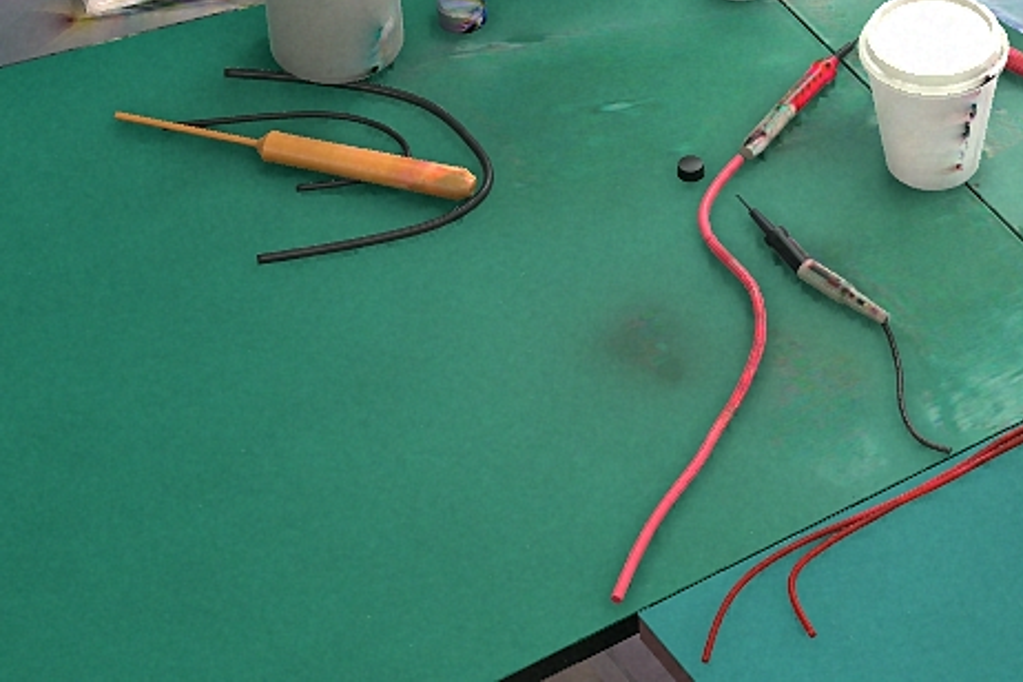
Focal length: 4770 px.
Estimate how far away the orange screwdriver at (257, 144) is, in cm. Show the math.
Physical span ≈ 21.9 cm
Opposite edges: (115, 116), (475, 187)
Span in pixels = √((475 − 115)² + (187 − 116)²) = 367 px
Depth = focal length × physical span / span in pixels = 4770 × 21.9 / 367 = 284.6 cm
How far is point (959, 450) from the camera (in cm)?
252.0
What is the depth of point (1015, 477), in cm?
250.5
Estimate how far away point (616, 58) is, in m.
2.76
